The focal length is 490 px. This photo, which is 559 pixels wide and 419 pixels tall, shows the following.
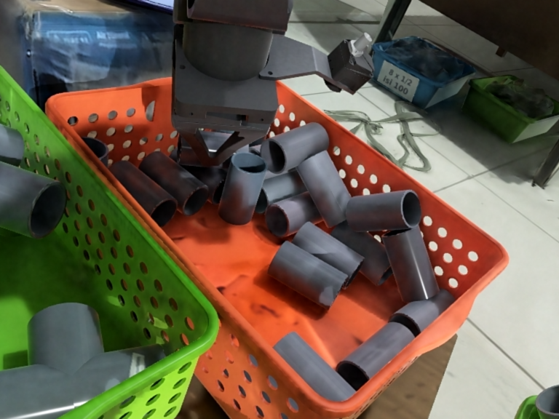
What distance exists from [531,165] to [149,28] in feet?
3.597

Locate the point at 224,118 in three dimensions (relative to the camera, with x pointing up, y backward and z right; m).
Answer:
(0.061, -0.334, -0.037)

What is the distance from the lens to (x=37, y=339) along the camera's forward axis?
0.268m

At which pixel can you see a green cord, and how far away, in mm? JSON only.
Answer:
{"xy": [397, 105], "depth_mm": 1310}

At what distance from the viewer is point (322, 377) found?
0.299 meters

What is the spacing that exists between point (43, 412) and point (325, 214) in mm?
253

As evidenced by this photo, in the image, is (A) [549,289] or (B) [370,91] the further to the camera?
(B) [370,91]

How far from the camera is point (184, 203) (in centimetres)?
40.2

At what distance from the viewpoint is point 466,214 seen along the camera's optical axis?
99.1cm

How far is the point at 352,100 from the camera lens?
49.76 inches

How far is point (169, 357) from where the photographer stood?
0.726 feet

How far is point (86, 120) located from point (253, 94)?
0.134m

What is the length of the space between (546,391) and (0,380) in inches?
11.36

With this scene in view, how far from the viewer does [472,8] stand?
121.5 centimetres

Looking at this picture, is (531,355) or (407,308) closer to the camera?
(407,308)

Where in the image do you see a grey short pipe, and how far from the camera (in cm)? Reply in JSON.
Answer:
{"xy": [386, 212], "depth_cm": 38.0}

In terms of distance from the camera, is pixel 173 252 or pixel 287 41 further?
pixel 287 41

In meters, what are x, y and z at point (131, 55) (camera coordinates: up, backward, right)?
(0.164, -0.534, -0.158)

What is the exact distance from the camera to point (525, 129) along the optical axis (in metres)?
1.307
